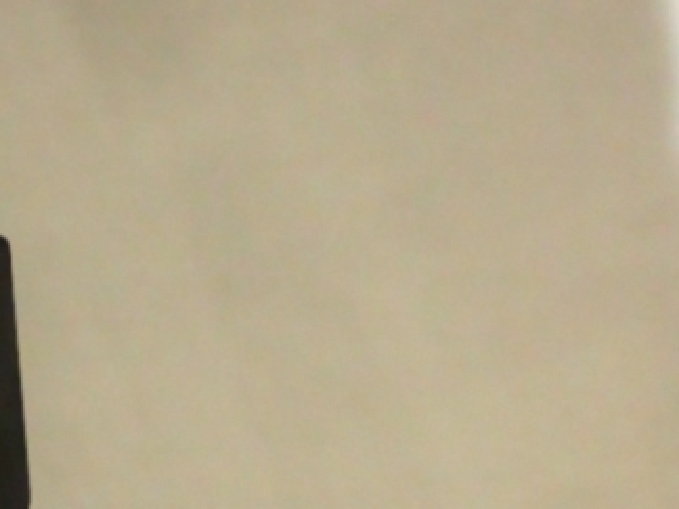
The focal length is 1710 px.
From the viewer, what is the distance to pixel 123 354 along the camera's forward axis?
0.132 m

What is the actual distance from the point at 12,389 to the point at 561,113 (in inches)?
1.91

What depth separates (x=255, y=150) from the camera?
0.118 meters

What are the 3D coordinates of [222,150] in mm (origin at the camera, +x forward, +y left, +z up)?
(118, 8, 7)

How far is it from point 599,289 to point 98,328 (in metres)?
0.038

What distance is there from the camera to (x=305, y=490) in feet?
0.461

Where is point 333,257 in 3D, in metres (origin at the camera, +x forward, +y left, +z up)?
(0.123, 0.000, 0.000)

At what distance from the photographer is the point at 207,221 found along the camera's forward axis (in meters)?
0.122

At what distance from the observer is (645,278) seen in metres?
0.121

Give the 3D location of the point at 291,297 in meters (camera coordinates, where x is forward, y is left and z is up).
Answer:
(0.126, 0.004, -0.003)

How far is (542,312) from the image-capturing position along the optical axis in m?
0.125

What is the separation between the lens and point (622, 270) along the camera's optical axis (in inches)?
4.77

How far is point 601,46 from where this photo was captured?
10.9 cm

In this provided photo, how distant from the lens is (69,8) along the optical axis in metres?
0.111
